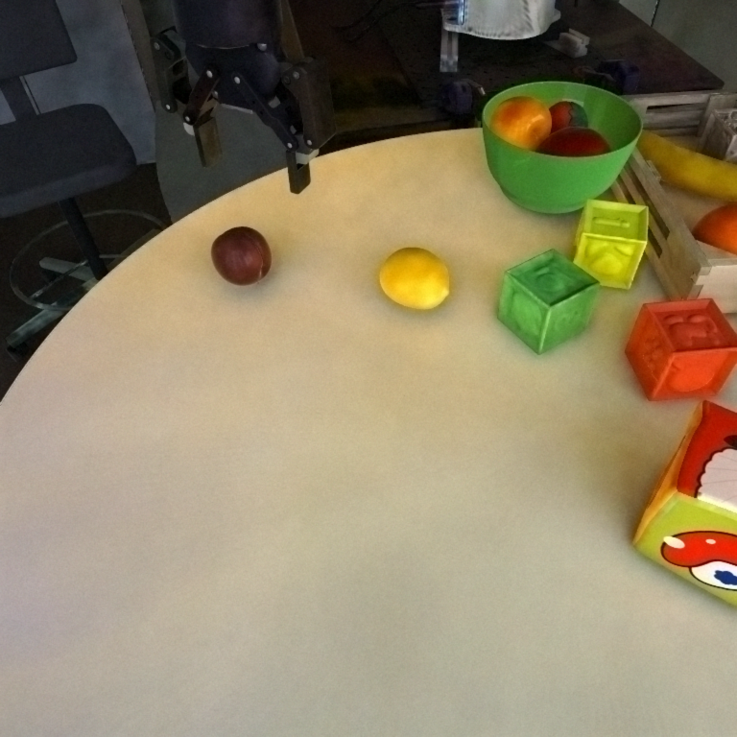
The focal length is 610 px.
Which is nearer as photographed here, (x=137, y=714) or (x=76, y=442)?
(x=137, y=714)

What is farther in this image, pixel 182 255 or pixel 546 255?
pixel 182 255

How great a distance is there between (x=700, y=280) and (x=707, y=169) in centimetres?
18.5

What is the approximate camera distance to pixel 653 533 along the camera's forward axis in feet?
1.18

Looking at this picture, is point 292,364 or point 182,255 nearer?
point 292,364

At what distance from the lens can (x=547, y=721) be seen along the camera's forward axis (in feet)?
1.08

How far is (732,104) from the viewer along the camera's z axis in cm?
68.0

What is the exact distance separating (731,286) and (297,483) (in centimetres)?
38.7

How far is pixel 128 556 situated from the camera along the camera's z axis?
40.2cm

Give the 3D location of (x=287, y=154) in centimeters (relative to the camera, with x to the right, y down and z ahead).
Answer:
(-6.3, -16.6, 47.1)

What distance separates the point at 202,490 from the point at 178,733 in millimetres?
151

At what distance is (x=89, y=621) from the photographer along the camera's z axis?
0.38 metres

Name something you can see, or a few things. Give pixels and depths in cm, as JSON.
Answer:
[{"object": "swivel chair", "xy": [39, 147], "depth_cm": 166.9}, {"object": "dark plum", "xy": [235, 261], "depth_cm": 53.6}, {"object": "yellow-green cube", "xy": [599, 233], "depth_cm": 52.5}, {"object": "red cube", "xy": [682, 352], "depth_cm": 42.7}, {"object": "green cube", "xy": [535, 291], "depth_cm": 48.1}, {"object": "yellow lemon", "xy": [410, 277], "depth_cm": 50.6}]

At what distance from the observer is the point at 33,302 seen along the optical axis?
1.80m

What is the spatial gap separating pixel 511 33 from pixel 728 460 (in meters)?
0.79

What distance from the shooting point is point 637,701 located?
0.33 metres

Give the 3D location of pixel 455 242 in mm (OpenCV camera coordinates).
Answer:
(87, -126, 608)

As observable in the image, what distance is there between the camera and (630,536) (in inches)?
15.58
